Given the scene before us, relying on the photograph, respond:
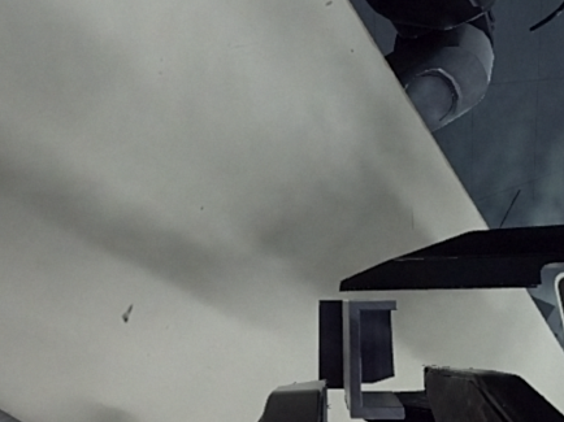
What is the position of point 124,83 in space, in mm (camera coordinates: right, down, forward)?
(-57, -48, 135)

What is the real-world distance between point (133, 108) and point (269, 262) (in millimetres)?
92

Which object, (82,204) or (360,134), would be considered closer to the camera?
(82,204)

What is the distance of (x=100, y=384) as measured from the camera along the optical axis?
0.16m

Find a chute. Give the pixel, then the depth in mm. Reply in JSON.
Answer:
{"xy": [352, 344], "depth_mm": 94}

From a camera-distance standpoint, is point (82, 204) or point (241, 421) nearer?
point (82, 204)

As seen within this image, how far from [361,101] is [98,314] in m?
0.15

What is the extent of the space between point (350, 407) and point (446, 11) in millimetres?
284

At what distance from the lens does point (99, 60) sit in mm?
130

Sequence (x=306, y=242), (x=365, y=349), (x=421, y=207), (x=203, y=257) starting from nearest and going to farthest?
(x=365, y=349), (x=203, y=257), (x=306, y=242), (x=421, y=207)

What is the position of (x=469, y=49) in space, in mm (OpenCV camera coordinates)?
(174, -148, 289)

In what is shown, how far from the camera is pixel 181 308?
169 millimetres

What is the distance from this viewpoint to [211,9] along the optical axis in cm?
13.9

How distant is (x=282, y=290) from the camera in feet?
0.62

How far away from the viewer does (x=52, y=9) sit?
121mm

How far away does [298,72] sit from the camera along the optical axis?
0.530 ft

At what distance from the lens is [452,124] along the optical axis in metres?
1.30

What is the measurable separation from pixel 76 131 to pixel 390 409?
0.13m
